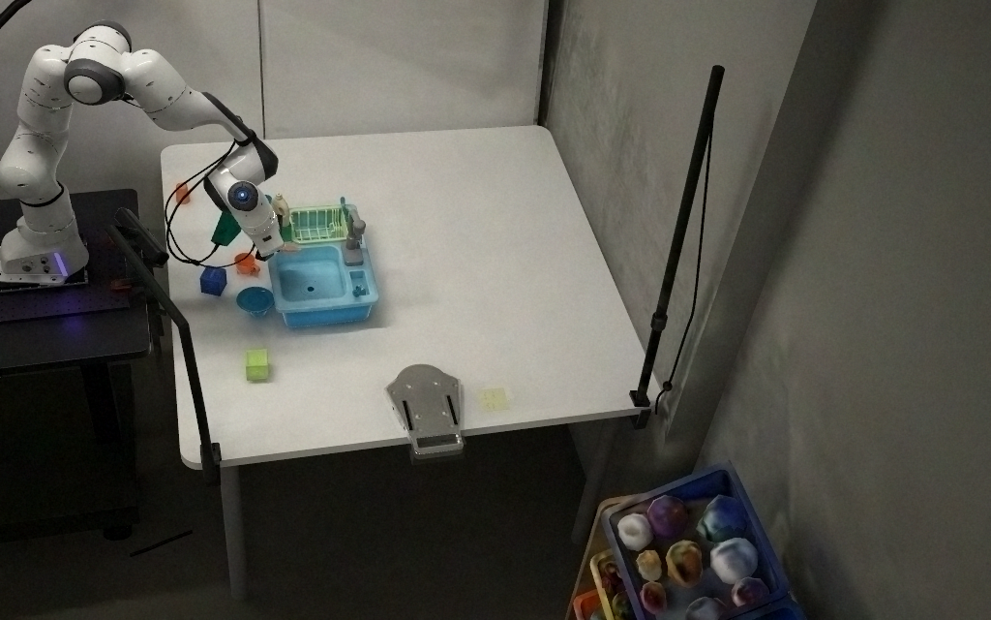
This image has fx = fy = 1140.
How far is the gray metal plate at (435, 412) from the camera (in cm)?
285.0
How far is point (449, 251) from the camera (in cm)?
326.2
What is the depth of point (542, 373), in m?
2.972
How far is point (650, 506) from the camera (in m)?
2.518
